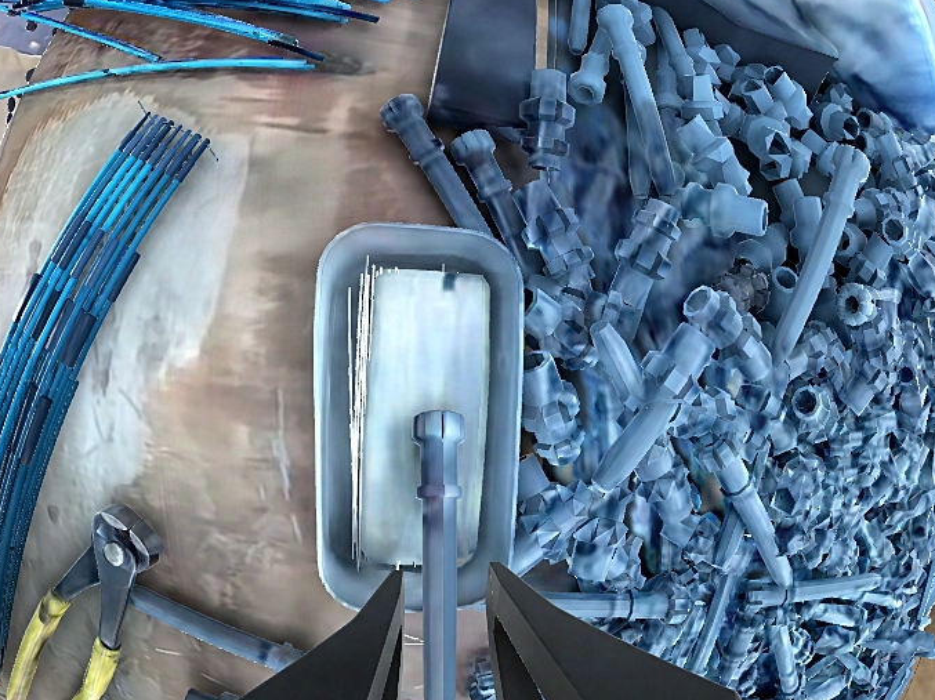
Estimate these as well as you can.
### How much distance separates the camera from the spot at [785, 686] (inches)?
roughly 6.1 inches

### Project the fingertip-to-blue-grey stem seen at [439, 522] vector onto the approach axis: how long is it (inches)?
roughly 0.9 inches

### camera image wise should i go up or down to be aiming at the spot at [20, 344]
up

### what sideways move puts the gripper in line with the spot at [785, 686] (inches)?
right by 8.1 inches

### how far do I still have to push forward to be even with the spot at [20, 344]
(in inches)
roughly 1.4 inches

### left/right + up/down from the gripper axis to the spot at [641, 412]
(in inches)
right by 2.6 inches / up by 1.4 inches

### sideways offset the spot at [20, 344] vs gripper
(in inches)
left by 6.6 inches

### How far forward of the tool tip is the spot at [641, 412], along the tool axis (inches)?
roughly 1.3 inches

